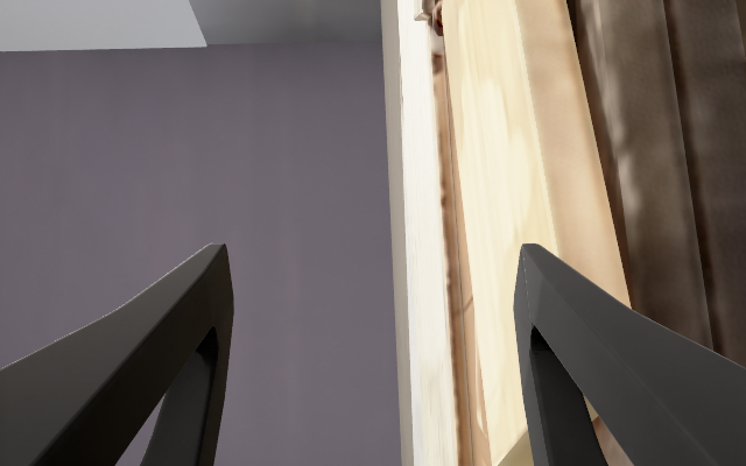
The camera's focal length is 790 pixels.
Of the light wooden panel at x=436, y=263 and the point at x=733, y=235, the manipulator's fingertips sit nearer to the point at x=733, y=235.
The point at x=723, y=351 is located 5.0 inches from the end effector's fingertips.
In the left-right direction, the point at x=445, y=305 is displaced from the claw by 1.9 inches right.
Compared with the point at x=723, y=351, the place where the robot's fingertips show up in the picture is higher.
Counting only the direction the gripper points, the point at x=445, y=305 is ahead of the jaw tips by 11.1 inches.
